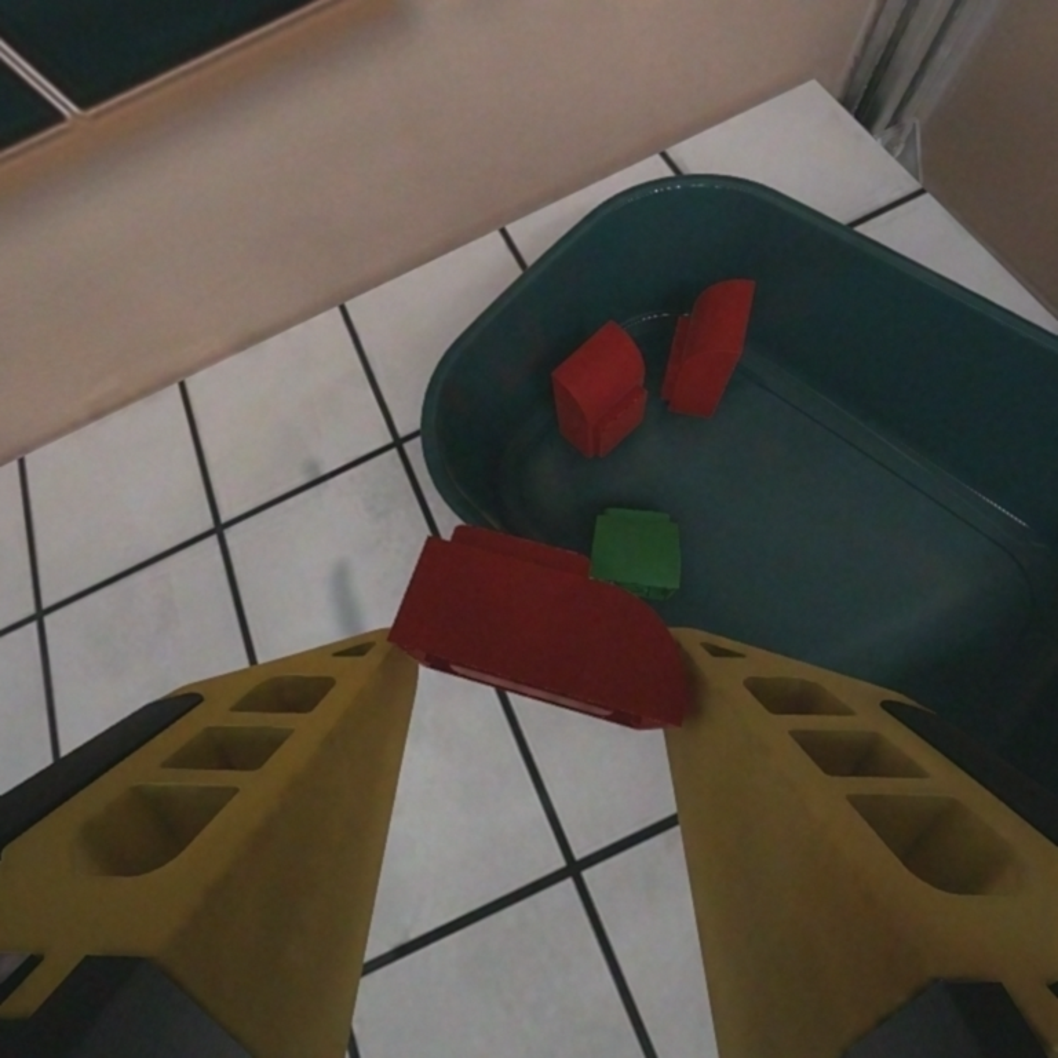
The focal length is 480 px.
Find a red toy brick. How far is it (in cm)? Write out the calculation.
Pixel: (491, 616)
Edges: (409, 583), (683, 664)
Size in the image = sqrt((683 - 409)^2 + (664 - 583)^2) = 286 px
Actual size ≈ 4.6 cm
Distance from the camera = focal length * actual size / size in the image = 480 * 4.6 / 286 = 7.7 cm
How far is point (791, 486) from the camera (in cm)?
20.7
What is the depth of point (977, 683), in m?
0.18
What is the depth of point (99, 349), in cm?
24.3
